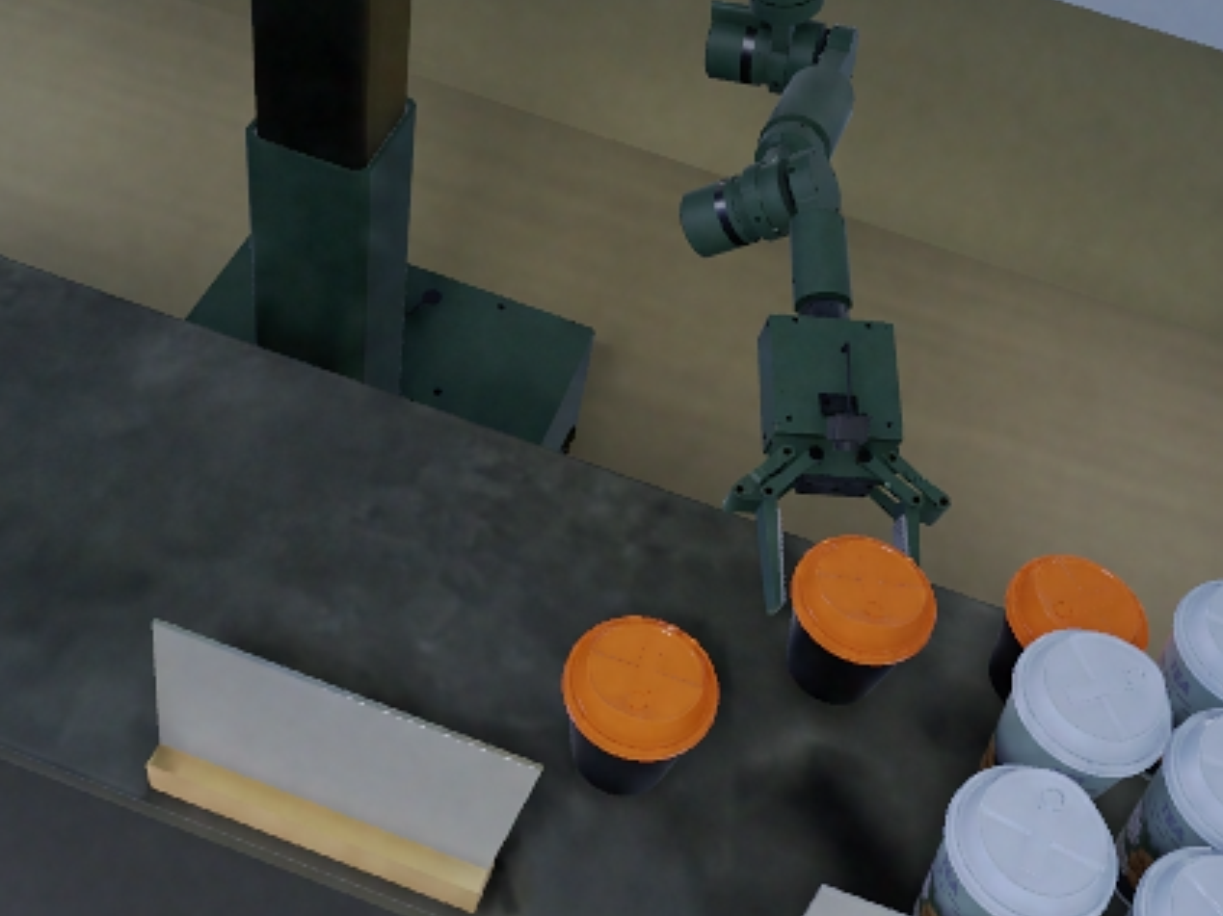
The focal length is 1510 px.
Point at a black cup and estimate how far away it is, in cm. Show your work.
Position in the image: (857, 680)
Edges: (789, 644), (872, 688)
Size in the image = sqrt((872 - 789)^2 + (688 - 644)^2) = 94 px
Real size: about 6.0 cm
Depth = focal length * real size / size in the image = 1510 * 6.0 / 94 = 96.4 cm
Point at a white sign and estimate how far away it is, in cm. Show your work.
Position in the image: (267, 770)
Edges: (156, 704), (505, 838)
Size in the image = sqrt((505 - 156)^2 + (838 - 704)^2) = 374 px
Real size: about 21.3 cm
Depth = focal length * real size / size in the image = 1510 * 21.3 / 374 = 86.0 cm
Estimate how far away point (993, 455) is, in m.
2.619
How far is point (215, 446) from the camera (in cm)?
106.5
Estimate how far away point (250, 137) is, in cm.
160.5
